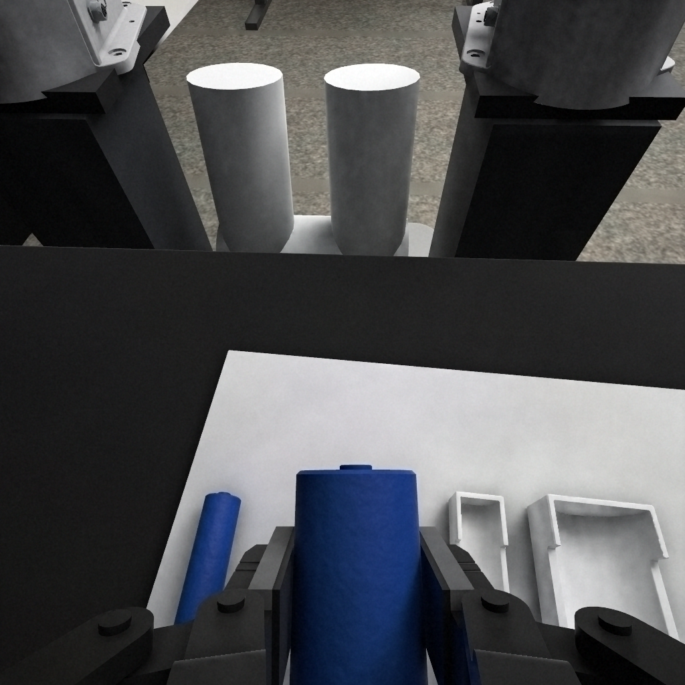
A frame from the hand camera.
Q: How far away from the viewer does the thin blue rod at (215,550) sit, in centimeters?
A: 14.8 cm
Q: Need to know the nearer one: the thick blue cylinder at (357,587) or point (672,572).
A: the thick blue cylinder at (357,587)
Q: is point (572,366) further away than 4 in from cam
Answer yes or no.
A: yes
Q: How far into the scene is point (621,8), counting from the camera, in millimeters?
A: 286 mm
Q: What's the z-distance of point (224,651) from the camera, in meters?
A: 0.063 m
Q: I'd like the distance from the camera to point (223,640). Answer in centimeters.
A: 6.5 cm
